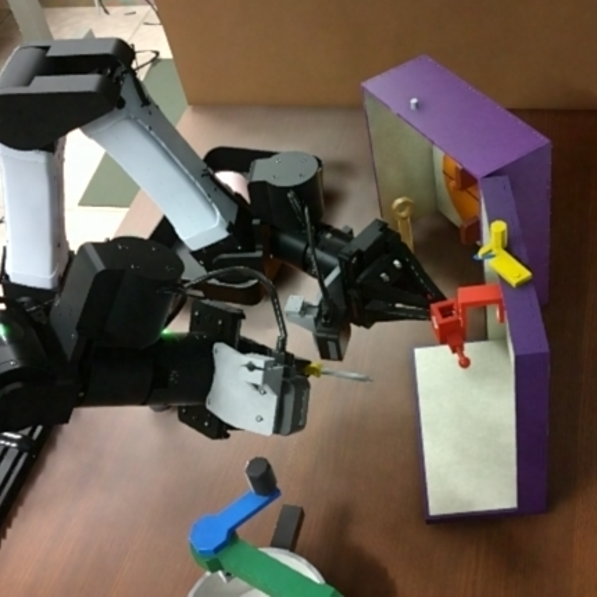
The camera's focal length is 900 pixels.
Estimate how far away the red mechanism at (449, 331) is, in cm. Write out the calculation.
True size ≈ 6.4 cm
Edges: (441, 301), (459, 366)
Size in the image = √((459 − 441)² + (366 − 301)²) = 67 px
Distance from the camera = focal length × true size ÷ size in the image = 900 × 6.4 ÷ 67 = 86.0 cm
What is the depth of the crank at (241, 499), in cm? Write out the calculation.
True size ≈ 8.0 cm
Edges: (193, 545), (273, 470)
Size in the image = √((273 − 193)² + (545 − 470)²) = 110 px
Distance from the camera = focal length × true size ÷ size in the image = 900 × 8.0 ÷ 110 = 65.5 cm
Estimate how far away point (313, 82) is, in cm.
141.2
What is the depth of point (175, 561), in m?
0.898
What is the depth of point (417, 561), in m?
0.864
